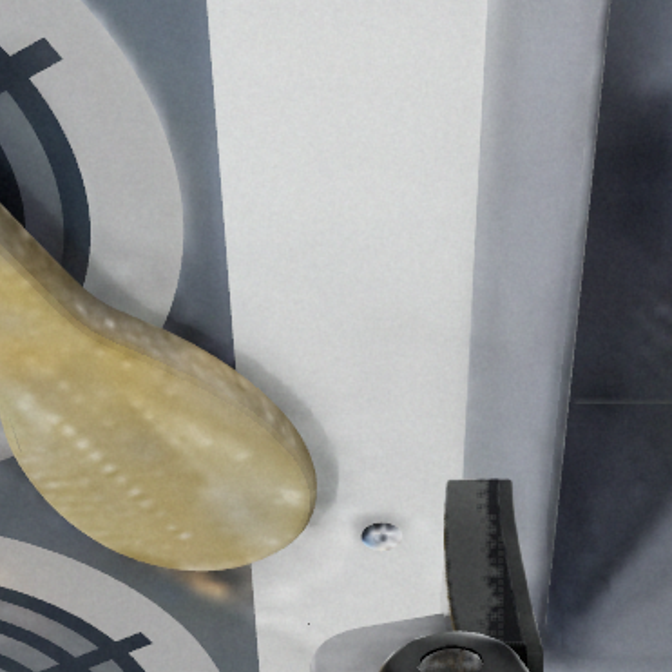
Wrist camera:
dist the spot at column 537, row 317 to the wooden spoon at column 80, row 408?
72 millimetres

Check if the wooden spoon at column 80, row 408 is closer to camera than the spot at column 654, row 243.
yes

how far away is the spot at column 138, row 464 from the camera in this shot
260 millimetres

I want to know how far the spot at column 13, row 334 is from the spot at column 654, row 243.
144 millimetres

